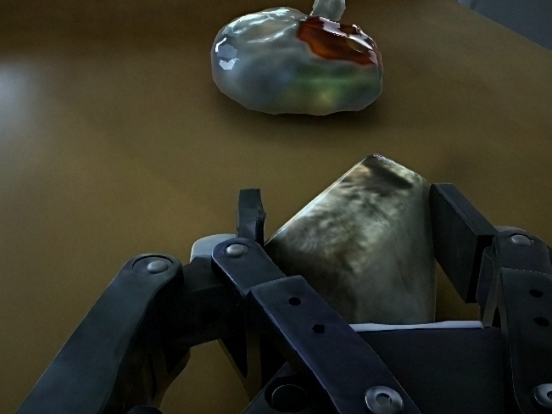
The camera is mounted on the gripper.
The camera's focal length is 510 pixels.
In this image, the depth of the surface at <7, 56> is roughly 312 millimeters.
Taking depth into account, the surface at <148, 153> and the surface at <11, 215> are 66 millimeters apart.
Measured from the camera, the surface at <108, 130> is 255 millimeters away.
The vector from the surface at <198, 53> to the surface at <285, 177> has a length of 142 millimeters.
